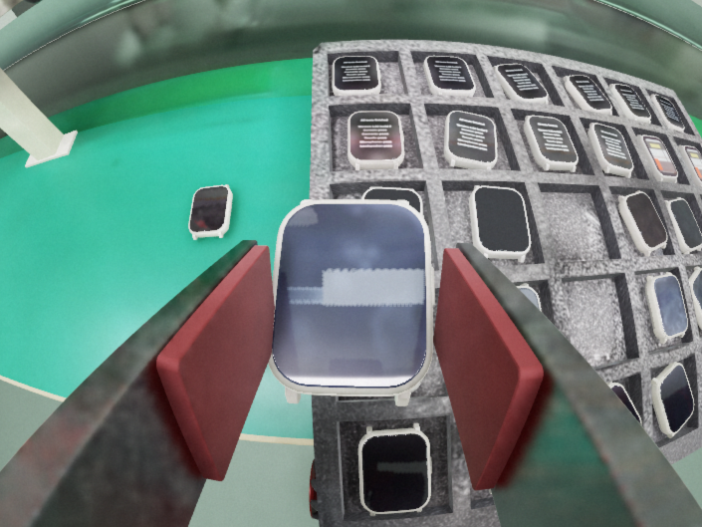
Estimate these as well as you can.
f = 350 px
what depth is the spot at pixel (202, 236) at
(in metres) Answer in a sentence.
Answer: The spot at pixel (202, 236) lies at roughly 0.282 metres from the camera.
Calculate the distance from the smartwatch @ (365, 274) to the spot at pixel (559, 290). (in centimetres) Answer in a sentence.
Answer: distance from the smartwatch @ (365, 274) to the spot at pixel (559, 290) is roughly 16.3 centimetres
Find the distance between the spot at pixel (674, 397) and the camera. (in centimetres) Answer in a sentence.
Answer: The estimated depth of the spot at pixel (674, 397) from the camera is 15.4 centimetres.
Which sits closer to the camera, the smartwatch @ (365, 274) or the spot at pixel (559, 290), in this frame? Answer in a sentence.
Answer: Of the smartwatch @ (365, 274) and the spot at pixel (559, 290), the shallower in depth is the smartwatch @ (365, 274).
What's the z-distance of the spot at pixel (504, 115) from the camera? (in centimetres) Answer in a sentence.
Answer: The estimated depth of the spot at pixel (504, 115) from the camera is 22.9 centimetres.
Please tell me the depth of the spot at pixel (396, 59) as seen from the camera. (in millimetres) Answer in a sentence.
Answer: The spot at pixel (396, 59) is at a depth of 264 millimetres.
